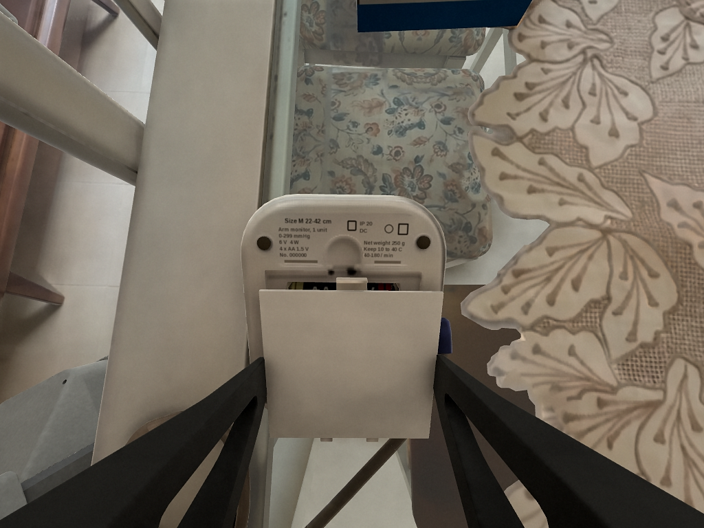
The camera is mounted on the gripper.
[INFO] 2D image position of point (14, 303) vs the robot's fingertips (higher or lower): higher
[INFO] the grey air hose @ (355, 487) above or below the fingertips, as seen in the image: below
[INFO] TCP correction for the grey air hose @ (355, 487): 0.003 metres right, 0.102 metres down
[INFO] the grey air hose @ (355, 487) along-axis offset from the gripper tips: 0.007 metres
